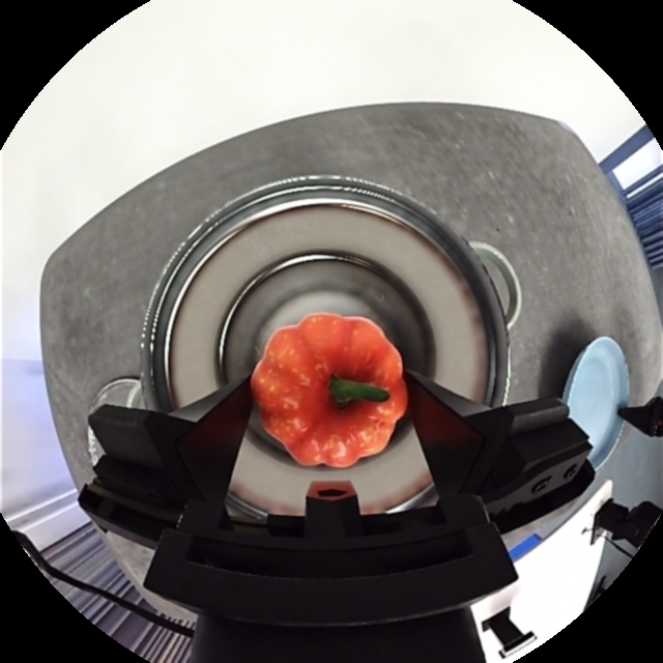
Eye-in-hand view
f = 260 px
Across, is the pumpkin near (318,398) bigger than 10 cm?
No.
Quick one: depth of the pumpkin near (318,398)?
About 11.0 cm.
